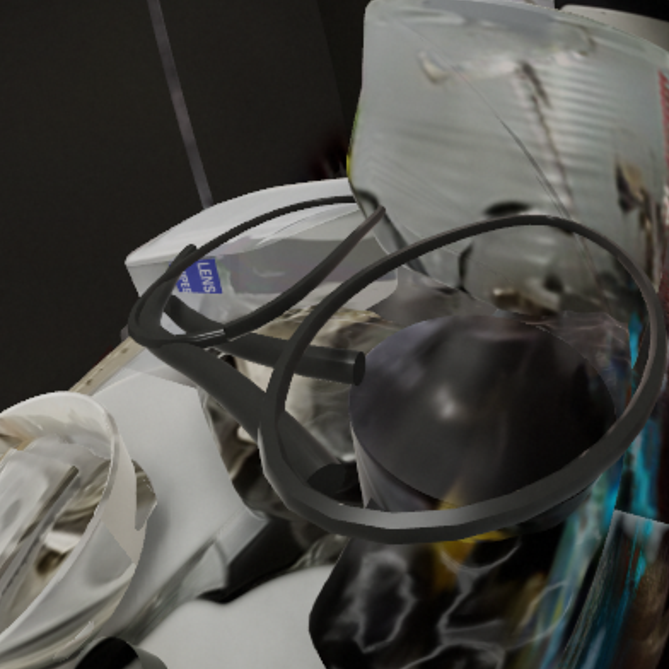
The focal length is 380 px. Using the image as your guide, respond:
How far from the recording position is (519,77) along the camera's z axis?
0.322 ft

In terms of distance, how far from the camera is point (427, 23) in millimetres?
102

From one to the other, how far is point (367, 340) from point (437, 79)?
93 millimetres

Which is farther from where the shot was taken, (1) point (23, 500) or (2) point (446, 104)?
(2) point (446, 104)

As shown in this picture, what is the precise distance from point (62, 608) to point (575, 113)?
200 mm

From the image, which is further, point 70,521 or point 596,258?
point 596,258

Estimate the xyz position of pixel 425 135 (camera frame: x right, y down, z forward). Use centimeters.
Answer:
(3.0, -6.6, 11.2)

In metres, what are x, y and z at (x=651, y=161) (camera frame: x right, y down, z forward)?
(0.109, -0.067, 0.092)

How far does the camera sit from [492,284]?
119 mm

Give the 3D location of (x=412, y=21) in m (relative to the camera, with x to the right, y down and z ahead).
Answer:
(0.029, -0.114, 0.103)

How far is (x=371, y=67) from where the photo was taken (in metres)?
0.117

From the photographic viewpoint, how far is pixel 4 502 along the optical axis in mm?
82

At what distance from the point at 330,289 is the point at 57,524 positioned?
138mm

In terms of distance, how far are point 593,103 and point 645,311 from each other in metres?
0.075

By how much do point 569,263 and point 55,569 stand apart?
0.177 meters

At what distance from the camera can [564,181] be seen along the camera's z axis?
10.0 centimetres

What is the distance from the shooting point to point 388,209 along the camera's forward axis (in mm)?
123

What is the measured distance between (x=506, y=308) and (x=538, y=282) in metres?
0.016

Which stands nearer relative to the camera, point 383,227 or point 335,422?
point 335,422

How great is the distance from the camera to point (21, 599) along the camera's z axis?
5.7 cm

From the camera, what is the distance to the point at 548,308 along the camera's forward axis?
11.5cm
